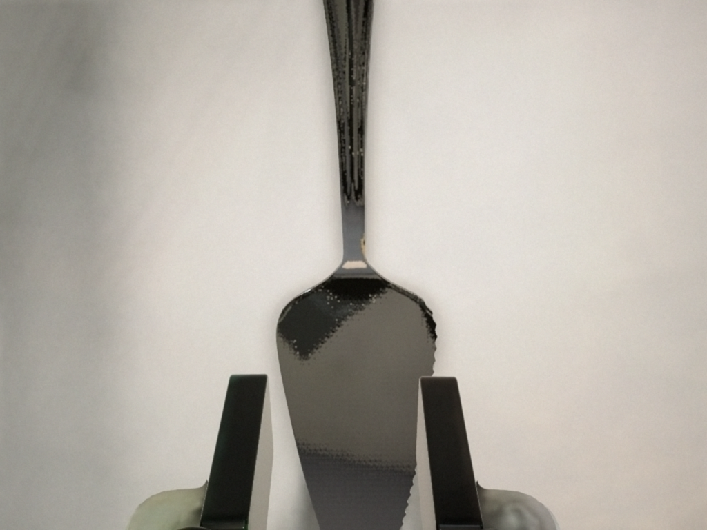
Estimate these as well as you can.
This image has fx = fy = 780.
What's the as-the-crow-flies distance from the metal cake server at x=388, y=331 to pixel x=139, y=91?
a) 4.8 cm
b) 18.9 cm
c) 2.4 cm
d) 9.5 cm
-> d
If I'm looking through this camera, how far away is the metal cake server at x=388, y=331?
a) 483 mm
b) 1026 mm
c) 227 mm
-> c
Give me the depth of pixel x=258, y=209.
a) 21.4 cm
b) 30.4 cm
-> a
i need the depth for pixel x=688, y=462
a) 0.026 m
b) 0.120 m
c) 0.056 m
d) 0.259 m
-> d
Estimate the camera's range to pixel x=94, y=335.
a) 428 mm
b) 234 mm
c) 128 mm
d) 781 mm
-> b
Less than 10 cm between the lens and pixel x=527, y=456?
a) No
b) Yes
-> a
